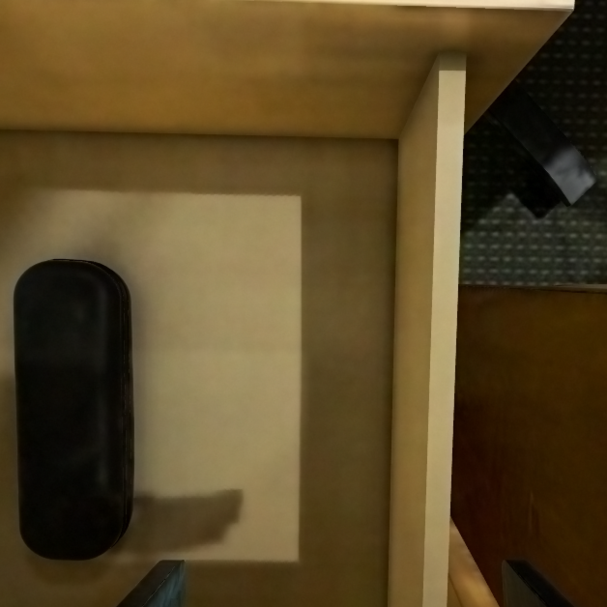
The black glasses case has a depth from the camera of 221 mm.
